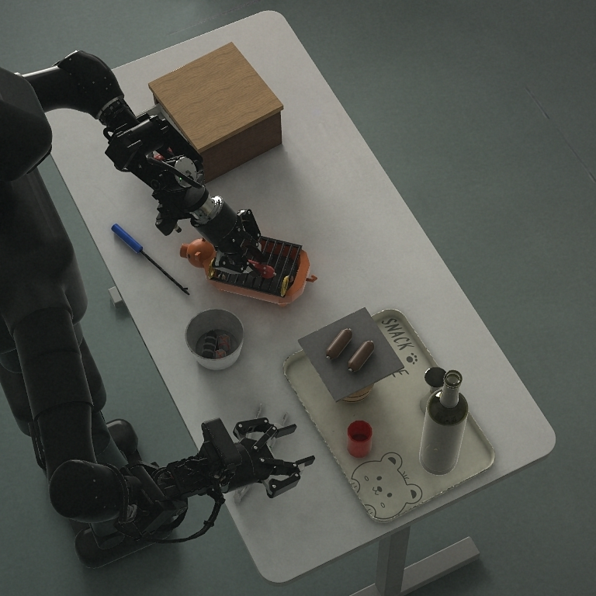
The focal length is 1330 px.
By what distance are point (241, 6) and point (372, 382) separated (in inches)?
75.79

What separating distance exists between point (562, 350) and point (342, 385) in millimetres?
1170

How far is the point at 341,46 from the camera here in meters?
3.877

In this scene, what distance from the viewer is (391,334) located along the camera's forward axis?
2548mm

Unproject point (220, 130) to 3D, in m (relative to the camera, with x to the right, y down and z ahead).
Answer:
(-0.153, -0.332, 2.647)

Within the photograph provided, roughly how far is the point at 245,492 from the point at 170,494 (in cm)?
31.0

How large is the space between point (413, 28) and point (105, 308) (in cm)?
125.6

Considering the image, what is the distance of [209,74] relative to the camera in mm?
2719

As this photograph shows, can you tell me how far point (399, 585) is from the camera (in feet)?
9.748

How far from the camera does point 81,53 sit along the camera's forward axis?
2358mm

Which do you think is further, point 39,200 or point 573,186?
point 573,186

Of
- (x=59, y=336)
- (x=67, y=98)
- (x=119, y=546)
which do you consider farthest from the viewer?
(x=119, y=546)

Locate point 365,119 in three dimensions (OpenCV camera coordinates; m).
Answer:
(0.191, -0.502, 3.743)

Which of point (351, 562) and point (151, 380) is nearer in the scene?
point (351, 562)

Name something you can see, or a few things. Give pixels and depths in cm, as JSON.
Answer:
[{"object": "red cup", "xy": [358, 439], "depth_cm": 242.4}, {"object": "poker", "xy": [130, 240], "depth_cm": 265.4}, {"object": "brown sausage", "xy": [331, 353], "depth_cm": 236.2}, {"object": "wine bottle", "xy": [448, 436], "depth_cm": 225.4}]

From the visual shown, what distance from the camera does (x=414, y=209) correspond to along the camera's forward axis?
3.586 meters

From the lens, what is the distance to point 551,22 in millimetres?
3908

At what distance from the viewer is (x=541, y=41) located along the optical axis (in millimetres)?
3873
